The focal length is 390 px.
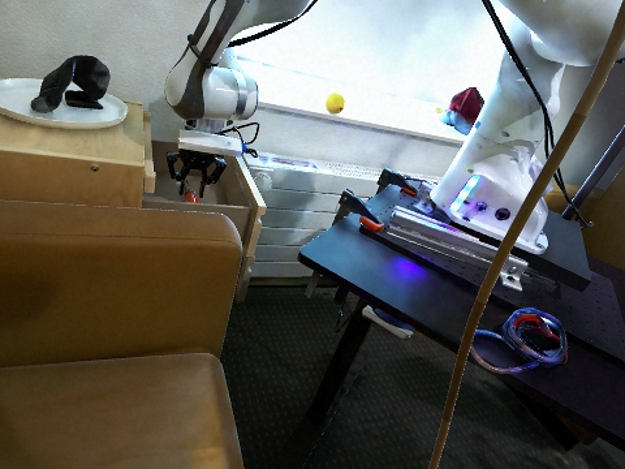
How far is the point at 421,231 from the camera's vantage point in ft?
2.337

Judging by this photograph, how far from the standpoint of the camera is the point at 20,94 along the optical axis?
0.813 meters

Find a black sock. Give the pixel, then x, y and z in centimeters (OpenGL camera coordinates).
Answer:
(50, 95), at (-50.9, 26.9, -74.4)

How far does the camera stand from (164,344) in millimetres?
724

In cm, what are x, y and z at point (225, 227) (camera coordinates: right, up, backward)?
(-15.2, 1.3, -68.3)

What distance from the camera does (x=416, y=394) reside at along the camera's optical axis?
141.3cm

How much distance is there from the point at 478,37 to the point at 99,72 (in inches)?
63.13

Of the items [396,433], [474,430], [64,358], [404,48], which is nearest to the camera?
[64,358]

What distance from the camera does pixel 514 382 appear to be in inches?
20.25

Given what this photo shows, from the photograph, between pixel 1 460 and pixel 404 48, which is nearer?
pixel 1 460

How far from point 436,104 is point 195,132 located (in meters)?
1.408

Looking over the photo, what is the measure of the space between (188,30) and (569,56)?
2.930 feet

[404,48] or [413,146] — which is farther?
[404,48]

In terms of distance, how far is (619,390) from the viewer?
21.62 inches

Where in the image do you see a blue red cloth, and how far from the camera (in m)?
(457, 124), 1.719 m

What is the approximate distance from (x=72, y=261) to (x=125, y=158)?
0.239 m

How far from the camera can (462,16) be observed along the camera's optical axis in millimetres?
1692

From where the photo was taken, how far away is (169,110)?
1.137 meters

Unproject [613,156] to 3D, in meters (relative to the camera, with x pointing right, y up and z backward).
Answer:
(0.613, 0.158, -0.827)
